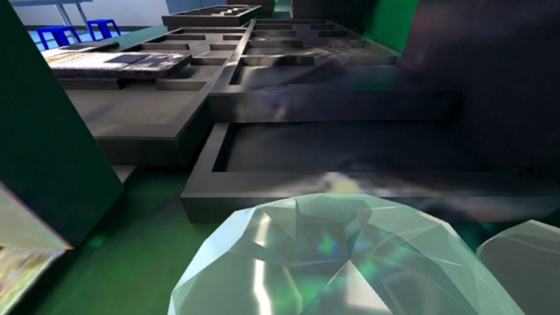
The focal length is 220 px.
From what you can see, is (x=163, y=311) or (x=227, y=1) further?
(x=227, y=1)

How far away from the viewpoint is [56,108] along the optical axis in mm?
89

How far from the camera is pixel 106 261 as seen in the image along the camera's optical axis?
0.100m

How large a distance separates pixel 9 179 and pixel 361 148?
167 millimetres

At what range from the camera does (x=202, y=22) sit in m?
0.530

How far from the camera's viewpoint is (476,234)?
11.1 cm

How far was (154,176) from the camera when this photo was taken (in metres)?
0.146

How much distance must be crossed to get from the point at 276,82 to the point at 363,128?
84mm

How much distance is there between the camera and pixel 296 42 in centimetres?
30.2

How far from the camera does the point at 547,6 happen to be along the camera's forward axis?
0.102m

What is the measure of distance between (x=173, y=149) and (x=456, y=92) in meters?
0.196

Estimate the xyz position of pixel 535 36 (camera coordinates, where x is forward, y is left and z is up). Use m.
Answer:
(0.107, -0.128, 0.061)

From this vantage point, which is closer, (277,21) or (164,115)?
(164,115)

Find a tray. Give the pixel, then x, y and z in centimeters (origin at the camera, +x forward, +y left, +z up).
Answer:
(289, 88), at (15.2, -0.7, 4.8)

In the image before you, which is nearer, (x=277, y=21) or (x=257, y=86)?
(x=257, y=86)

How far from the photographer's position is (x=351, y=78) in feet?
0.653

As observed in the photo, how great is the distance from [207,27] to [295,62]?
1.322 ft

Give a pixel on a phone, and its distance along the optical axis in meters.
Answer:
[99, 60], 0.241 meters

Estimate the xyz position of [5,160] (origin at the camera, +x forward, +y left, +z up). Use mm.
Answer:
(73, 92, -1)
